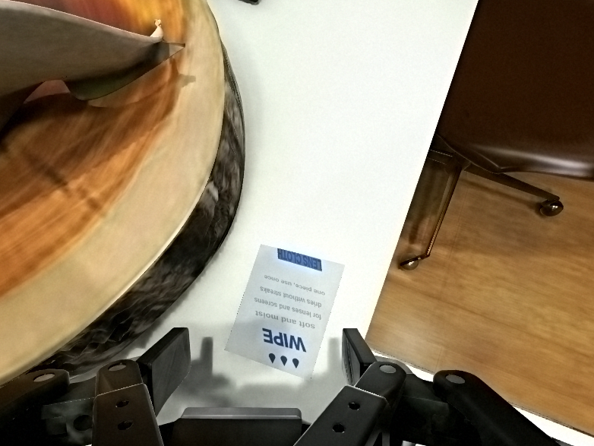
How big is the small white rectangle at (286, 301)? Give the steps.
Real span ≈ 7.6 cm
Opposite edges: (267, 365), (301, 253)
Span in pixels = √((301 − 267)² + (365 − 253)²) = 117 px
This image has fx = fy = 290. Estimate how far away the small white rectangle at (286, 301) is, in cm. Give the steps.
Depth = focal length × real span / span in pixels = 290 × 7.6 / 117 = 18.8 cm
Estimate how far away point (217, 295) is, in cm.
19.5
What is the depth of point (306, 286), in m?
0.194
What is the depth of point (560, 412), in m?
0.864
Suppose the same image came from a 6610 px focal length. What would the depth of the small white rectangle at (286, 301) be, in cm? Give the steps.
Depth = focal length × real span / span in pixels = 6610 × 7.6 / 117 = 429.4 cm
